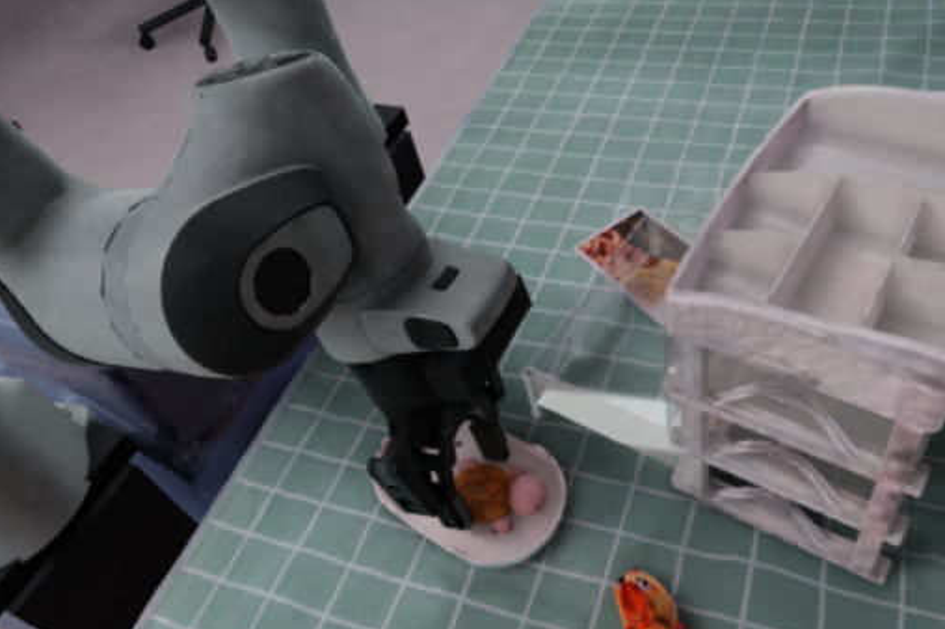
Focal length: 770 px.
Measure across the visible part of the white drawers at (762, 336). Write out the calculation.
Physical span ≈ 30.8 cm
Edges: (694, 498), (870, 85)
Apparent span = √((870 - 694)² + (498 - 85)²) = 449 px
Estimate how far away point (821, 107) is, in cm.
53.0
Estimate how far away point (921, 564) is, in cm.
51.7
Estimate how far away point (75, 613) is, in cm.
65.7
